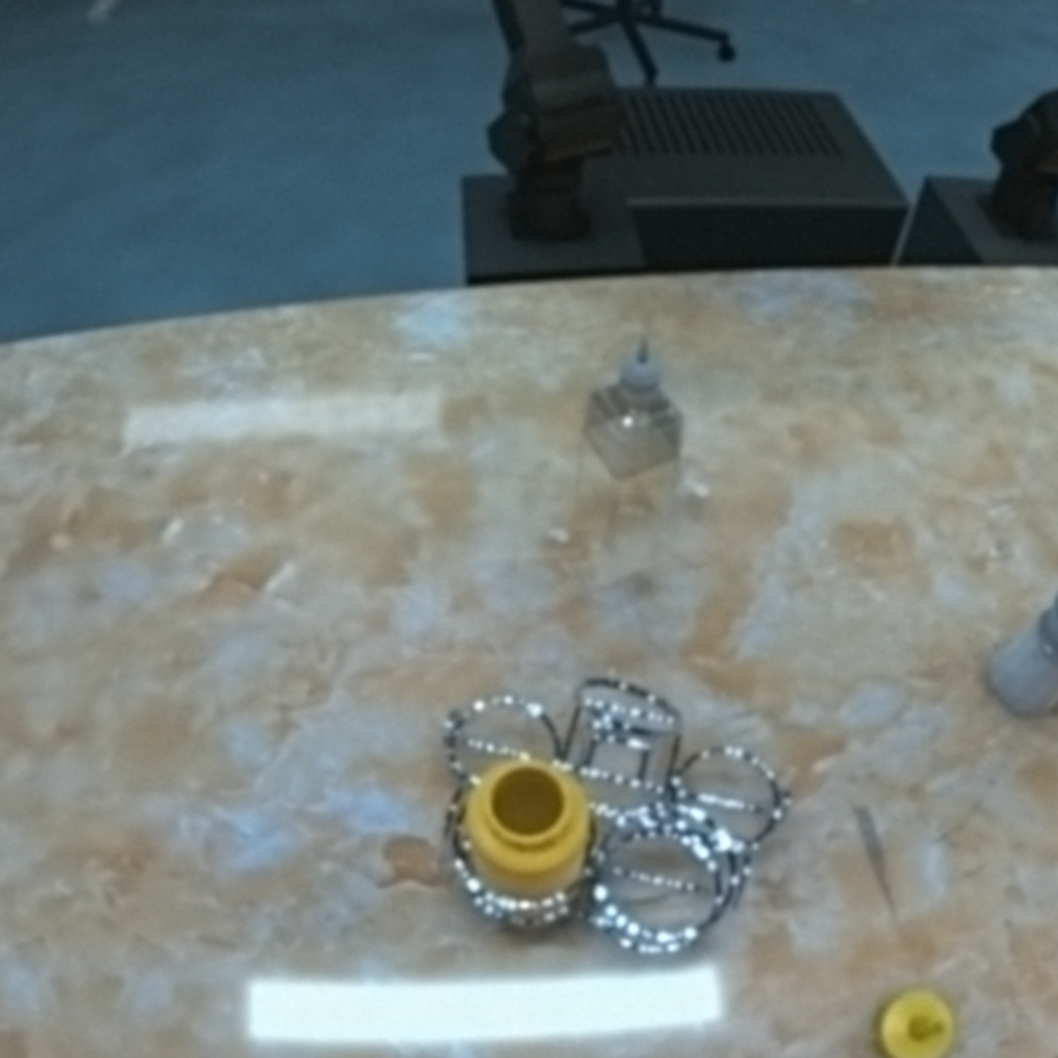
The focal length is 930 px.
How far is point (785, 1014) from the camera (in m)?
0.38
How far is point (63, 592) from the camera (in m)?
0.49
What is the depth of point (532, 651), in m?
0.50
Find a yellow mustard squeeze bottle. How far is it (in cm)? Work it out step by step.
Location: (511, 862)
Edge pixels: (468, 829), (587, 829)
Size in pixels = 587 − 468 = 119 px
True size ≈ 4.4 cm
Distance = focal length × true size ÷ size in pixels = 930 × 4.4 ÷ 119 = 34.4 cm
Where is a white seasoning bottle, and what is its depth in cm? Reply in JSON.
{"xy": [1032, 692], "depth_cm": 46.8}
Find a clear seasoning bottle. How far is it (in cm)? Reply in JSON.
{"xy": [623, 436], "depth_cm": 46.8}
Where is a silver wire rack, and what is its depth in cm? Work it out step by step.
Location: (763, 840)
Edge pixels: (450, 775), (763, 846)
Size in pixels = √((763 − 450)² + (846 − 775)²) = 321 px
True size ≈ 15.0 cm
Distance = focal length × true size ÷ size in pixels = 930 × 15.0 ÷ 321 = 43.5 cm
